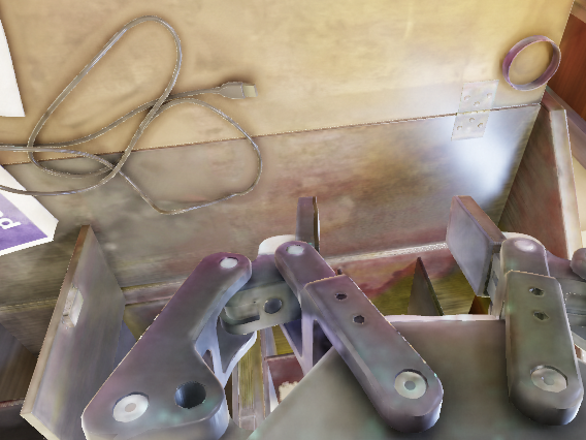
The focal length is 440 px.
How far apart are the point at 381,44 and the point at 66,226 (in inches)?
16.25

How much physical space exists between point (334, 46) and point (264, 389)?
0.391 metres

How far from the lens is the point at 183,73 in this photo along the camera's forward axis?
1.394ft

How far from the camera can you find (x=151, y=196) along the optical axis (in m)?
0.522

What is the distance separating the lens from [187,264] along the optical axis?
61.1cm

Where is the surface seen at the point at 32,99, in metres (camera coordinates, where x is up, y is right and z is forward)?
(0.112, -0.242, 0.430)

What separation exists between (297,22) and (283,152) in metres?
0.141

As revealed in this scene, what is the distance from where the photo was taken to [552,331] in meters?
0.085

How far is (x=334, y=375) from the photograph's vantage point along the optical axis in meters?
0.086

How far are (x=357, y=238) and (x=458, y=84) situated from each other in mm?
245

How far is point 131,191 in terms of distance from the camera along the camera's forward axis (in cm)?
51.3

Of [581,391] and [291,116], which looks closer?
[581,391]

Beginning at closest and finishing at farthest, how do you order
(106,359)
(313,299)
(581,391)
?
(581,391), (313,299), (106,359)

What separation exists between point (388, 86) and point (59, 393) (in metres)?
0.437

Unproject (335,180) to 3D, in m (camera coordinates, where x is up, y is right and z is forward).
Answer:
(0.049, 0.053, 0.532)

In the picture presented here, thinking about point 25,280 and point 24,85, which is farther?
point 25,280

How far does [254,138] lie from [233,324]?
0.377 metres

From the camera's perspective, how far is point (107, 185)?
504 millimetres

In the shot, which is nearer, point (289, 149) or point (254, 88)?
point (254, 88)

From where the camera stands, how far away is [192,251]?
0.593m

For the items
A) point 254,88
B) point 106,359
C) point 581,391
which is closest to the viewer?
point 581,391

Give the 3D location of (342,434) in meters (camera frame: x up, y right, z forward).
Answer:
(-0.037, 0.008, 0.074)

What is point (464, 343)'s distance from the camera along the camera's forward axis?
9.2 centimetres
